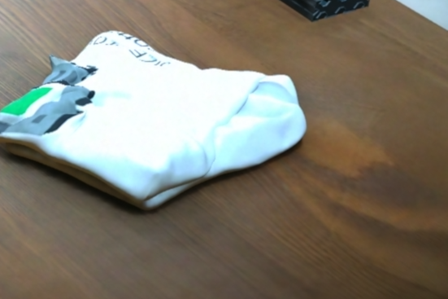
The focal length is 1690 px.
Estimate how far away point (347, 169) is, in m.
1.181
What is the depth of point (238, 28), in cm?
134.4
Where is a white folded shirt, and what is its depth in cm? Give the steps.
Pixel: (119, 85)
Edges: (27, 93), (272, 157)
Size in the image = √((272 − 27)² + (157 − 93)²) = 253 px
Real size ≈ 17.5 cm
Depth = focal length × real size ÷ size in the image = 1690 × 17.5 ÷ 253 = 116.9 cm
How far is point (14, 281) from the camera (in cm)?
103.5
